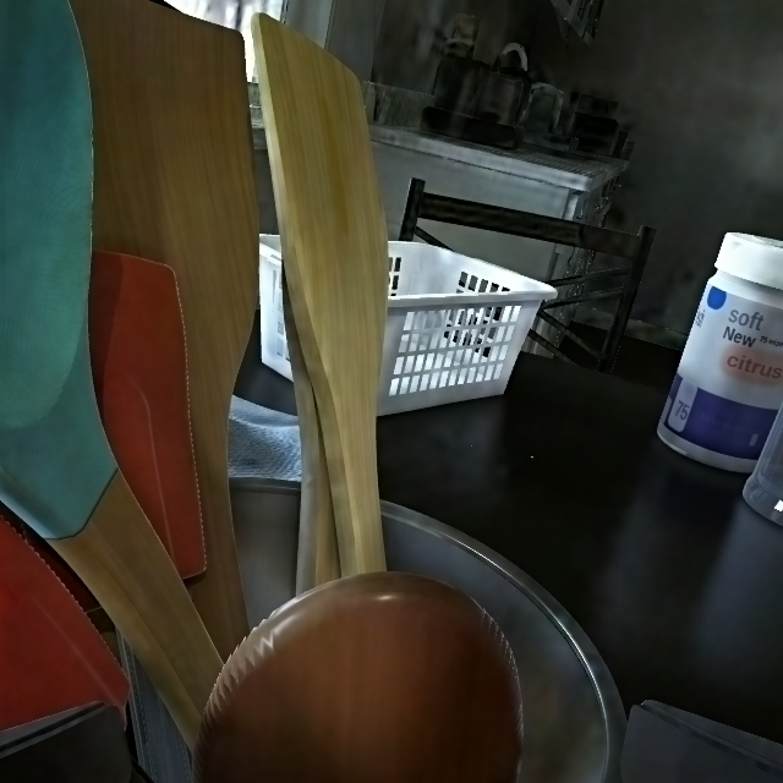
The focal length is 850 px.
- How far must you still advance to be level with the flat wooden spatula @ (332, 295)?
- 142 mm
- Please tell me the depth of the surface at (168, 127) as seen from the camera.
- 232 mm
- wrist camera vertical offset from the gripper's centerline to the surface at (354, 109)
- up: 28 mm
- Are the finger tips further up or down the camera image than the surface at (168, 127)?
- down
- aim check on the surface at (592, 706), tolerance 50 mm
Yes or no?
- no
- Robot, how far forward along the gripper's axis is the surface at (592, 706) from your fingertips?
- 64 mm
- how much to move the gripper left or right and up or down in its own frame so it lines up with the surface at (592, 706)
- right: 47 mm and down: 73 mm
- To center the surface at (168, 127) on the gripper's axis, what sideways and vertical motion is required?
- left: 59 mm and up: 29 mm
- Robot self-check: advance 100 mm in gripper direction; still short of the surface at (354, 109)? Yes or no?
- yes
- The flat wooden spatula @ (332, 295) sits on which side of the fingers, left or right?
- left
